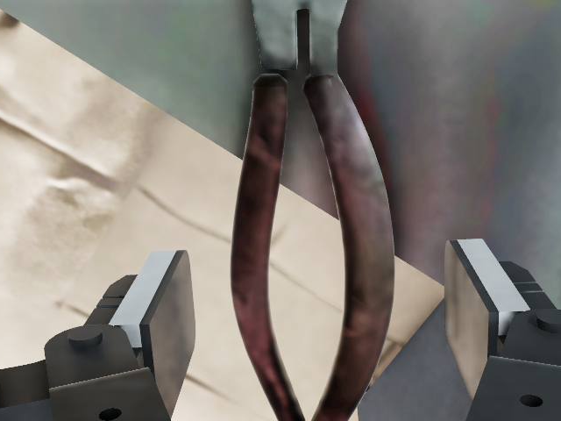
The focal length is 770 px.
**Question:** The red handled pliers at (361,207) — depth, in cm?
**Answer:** Roughly 17 cm from the viewpoint.

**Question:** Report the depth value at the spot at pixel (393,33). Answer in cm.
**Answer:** The spot at pixel (393,33) sits about 16 cm away.

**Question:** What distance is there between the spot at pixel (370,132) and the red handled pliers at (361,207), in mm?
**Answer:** I'd say 17 mm.

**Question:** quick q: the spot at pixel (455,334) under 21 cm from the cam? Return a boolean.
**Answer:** True

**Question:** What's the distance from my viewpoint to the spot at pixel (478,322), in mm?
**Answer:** It's roughly 127 mm from the lens.

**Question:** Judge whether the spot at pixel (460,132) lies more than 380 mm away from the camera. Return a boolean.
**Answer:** False

